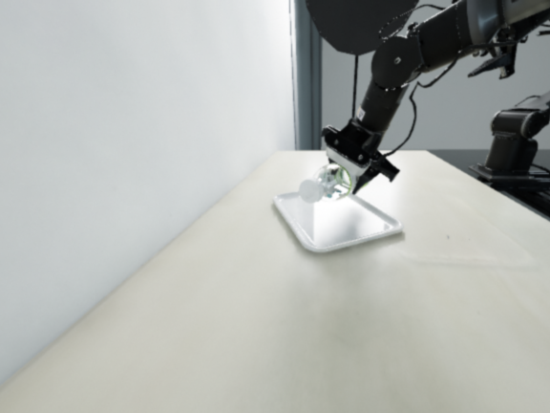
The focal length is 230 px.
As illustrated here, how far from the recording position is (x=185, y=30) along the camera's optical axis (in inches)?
18.19

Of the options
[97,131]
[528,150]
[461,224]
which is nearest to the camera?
[97,131]

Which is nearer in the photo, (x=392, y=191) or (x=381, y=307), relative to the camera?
(x=381, y=307)

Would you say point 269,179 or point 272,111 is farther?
point 272,111

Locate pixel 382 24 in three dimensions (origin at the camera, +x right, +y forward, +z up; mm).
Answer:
(706, 1392, 1174)

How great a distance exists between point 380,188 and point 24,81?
0.622 metres

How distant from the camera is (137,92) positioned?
1.200 ft

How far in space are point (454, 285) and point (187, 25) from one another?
0.630 meters

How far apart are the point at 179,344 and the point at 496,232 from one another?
508 mm

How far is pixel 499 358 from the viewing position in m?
0.184

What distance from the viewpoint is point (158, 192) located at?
411 millimetres

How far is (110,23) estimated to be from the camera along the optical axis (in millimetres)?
324

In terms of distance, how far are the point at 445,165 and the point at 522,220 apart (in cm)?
41.0

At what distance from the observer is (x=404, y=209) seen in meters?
0.464

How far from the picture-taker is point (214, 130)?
0.571m

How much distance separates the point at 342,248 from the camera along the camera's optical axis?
365 millimetres

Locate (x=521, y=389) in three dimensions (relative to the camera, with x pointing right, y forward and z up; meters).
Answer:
(0.205, 0.162, -0.152)
